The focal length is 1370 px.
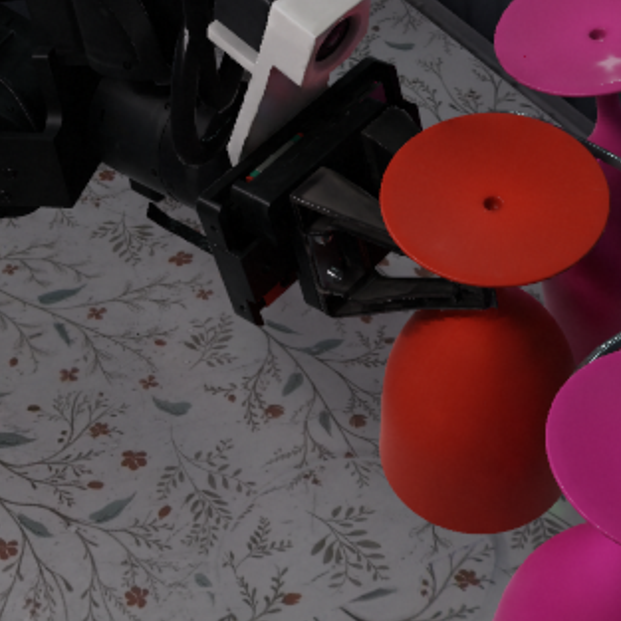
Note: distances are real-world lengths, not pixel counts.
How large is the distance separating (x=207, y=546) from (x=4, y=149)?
0.303 meters

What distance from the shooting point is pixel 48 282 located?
3.207 feet

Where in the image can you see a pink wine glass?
(600, 56)

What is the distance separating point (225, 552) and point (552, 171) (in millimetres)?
391

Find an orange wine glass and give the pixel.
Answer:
(475, 381)

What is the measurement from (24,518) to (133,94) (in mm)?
334

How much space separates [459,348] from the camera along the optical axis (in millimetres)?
506

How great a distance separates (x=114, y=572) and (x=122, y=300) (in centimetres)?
24.0

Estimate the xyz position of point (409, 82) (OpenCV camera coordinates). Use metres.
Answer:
(0.083, -0.192, 1.154)

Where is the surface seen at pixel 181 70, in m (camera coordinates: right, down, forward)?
(-0.047, -0.087, 0.495)

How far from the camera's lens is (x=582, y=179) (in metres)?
0.460

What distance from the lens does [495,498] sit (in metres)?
0.546

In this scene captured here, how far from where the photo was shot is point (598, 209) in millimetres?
451

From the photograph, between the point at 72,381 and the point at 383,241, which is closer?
the point at 383,241

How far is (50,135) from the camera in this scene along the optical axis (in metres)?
0.566

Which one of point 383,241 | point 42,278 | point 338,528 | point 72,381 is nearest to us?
point 383,241

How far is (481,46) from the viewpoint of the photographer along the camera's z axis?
4.024 feet

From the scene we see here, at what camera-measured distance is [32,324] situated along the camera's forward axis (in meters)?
0.944

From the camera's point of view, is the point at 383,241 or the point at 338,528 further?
the point at 338,528
